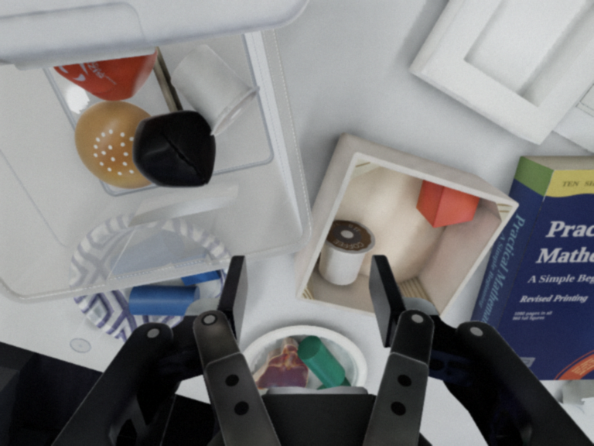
I'm trying to figure out if the spot at pixel x=578, y=409 or the spot at pixel x=161, y=413 is closer to the camera. Which?
=> The spot at pixel x=578, y=409.
Who's farther from the camera here, the spot at pixel x=22, y=51 or the spot at pixel x=137, y=163?
=> The spot at pixel x=137, y=163.
Which of these two is further from the camera: the spot at pixel x=534, y=439, the spot at pixel x=399, y=307?
=> The spot at pixel x=399, y=307.
How far would I have to move to get from the spot at pixel x=534, y=439 to the spot at pixel x=578, y=409 in a straight line?
=> About 53.1 cm.
In three-dimensional space, how far apart are the spot at pixel x=161, y=413 and the spot at pixel x=137, y=163?
=> About 135.6 cm.
I'd like the distance from the camera to the spot at pixel x=435, y=180.
=> About 24.2 cm.
